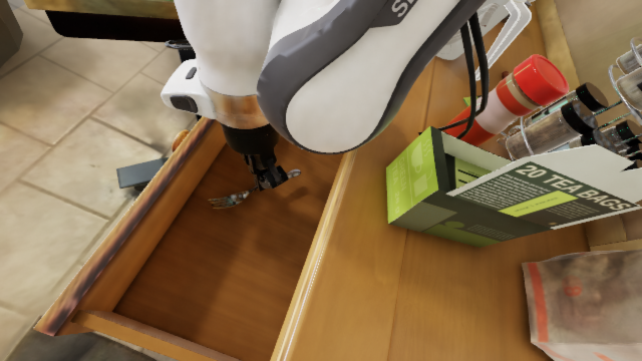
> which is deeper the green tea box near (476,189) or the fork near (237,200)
The fork is more distant.
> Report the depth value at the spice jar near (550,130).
Somewhere near 35.7 centimetres.
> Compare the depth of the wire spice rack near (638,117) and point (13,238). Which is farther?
point (13,238)
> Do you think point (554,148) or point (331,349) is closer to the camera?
Closer: point (331,349)
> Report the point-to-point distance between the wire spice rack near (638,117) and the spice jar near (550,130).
Around 7.7 centimetres.
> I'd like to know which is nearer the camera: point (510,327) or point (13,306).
Should be point (510,327).
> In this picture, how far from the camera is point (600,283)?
Around 27.0 centimetres.
